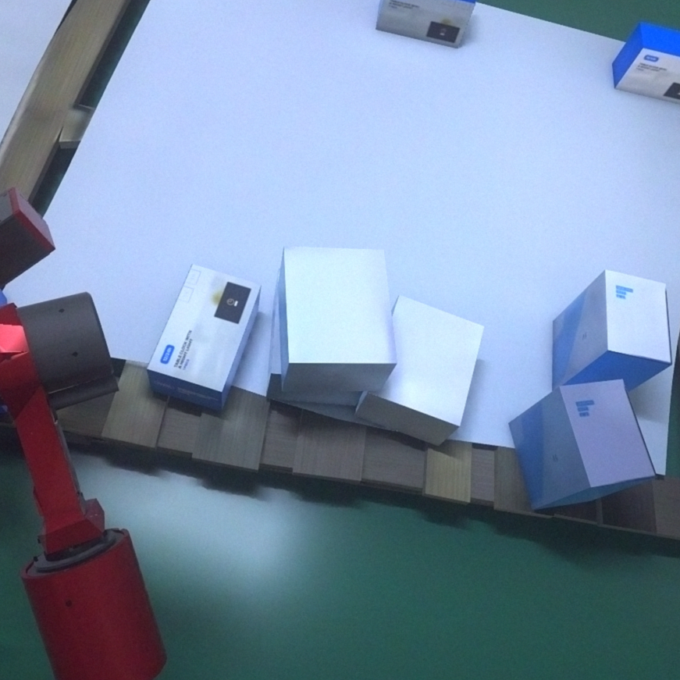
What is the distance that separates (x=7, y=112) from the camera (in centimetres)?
99.3

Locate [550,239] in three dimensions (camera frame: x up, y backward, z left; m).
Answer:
(0.167, -1.073, -0.351)

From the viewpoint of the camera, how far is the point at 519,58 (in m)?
1.26

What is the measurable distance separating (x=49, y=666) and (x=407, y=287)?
0.69 meters

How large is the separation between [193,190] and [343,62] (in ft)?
1.31

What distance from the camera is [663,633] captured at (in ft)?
3.00

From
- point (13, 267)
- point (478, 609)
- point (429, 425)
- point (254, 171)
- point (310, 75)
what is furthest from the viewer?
point (310, 75)

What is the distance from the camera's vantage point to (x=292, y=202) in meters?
1.01

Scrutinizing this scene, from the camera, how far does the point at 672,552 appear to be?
0.97 m

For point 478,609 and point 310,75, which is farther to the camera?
point 310,75

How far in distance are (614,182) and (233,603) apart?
94.5 centimetres

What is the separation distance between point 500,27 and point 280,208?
0.65m

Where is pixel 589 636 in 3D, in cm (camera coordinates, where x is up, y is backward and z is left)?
(-41.7, -89.4, -35.0)

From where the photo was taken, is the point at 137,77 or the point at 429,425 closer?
the point at 429,425

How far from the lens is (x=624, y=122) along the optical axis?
1230 millimetres

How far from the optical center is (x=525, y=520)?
0.95 metres

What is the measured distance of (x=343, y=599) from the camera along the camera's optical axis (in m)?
0.86
